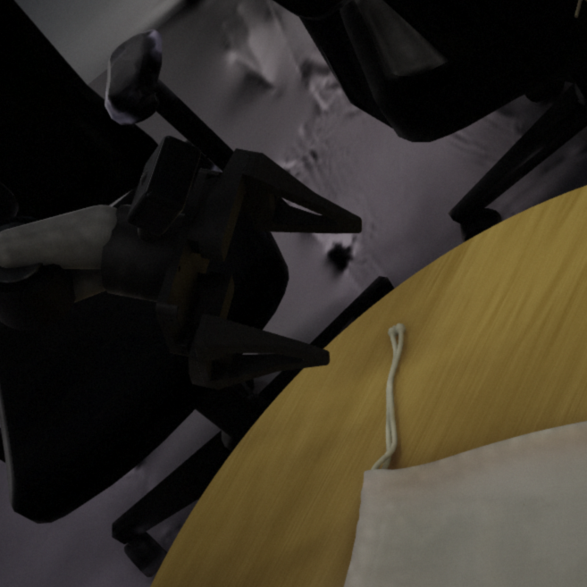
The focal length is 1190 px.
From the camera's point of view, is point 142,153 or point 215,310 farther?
point 142,153

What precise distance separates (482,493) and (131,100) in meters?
1.06

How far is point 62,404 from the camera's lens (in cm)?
174.7

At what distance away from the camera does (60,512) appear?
163.6 centimetres

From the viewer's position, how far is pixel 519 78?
160.6cm

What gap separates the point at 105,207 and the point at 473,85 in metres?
0.97

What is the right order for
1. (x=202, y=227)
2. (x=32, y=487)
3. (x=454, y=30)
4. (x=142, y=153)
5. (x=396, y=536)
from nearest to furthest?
(x=396, y=536) < (x=202, y=227) < (x=454, y=30) < (x=32, y=487) < (x=142, y=153)

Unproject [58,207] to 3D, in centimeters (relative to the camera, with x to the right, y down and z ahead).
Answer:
(-37.5, -13.7, 189.6)

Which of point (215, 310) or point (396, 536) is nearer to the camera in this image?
point (396, 536)

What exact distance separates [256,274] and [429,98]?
0.34m

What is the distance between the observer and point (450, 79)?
1.60 meters

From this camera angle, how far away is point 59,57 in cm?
181.0

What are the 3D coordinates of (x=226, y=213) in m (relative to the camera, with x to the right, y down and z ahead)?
(-0.040, -0.048, 0.715)

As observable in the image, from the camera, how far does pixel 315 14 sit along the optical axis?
163.1cm

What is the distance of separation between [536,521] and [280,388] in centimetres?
140.2

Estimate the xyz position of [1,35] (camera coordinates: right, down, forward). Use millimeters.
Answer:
(-439, -388, 1781)

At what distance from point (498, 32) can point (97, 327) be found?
2.390 feet

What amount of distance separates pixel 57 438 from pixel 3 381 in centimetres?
24.9

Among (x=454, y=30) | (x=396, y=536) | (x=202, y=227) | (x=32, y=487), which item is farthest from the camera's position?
(x=32, y=487)

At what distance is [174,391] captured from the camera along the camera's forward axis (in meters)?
1.58

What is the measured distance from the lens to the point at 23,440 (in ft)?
5.71

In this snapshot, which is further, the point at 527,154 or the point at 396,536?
the point at 527,154

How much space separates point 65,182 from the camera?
6.192 ft
